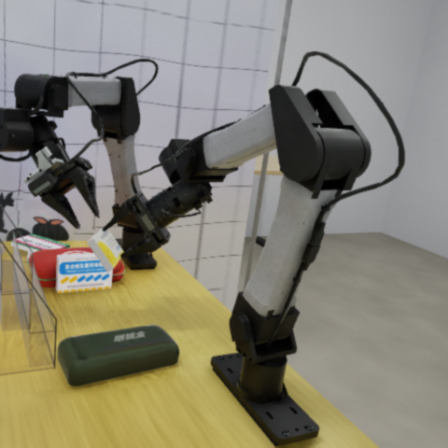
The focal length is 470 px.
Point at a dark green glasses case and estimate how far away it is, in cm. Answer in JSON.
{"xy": [80, 360], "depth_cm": 70.3}
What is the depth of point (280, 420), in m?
0.642
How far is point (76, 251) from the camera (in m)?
1.113
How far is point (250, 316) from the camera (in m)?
0.666
